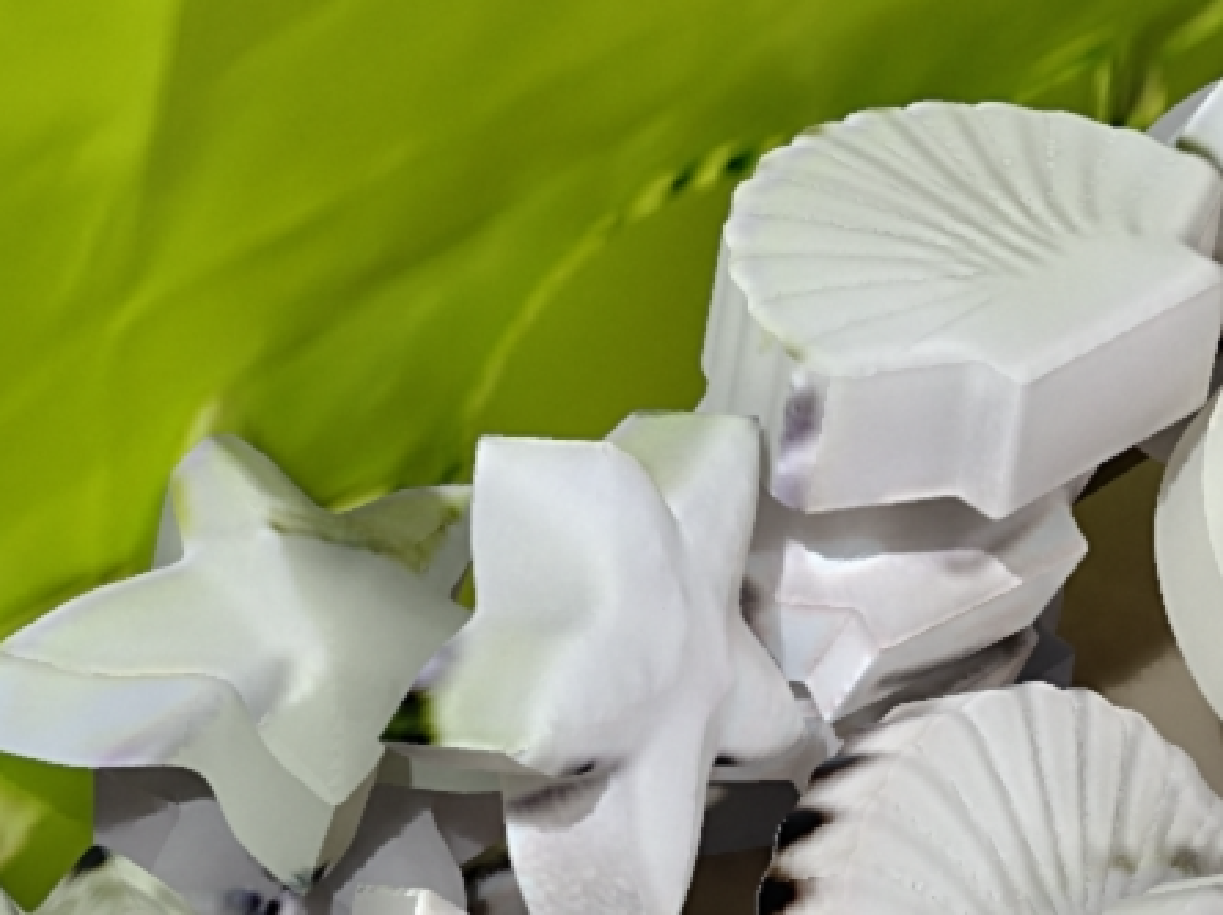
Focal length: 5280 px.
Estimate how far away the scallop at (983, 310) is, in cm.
70.4
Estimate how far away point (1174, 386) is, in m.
0.69
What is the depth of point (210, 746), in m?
0.67
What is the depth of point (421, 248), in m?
0.69
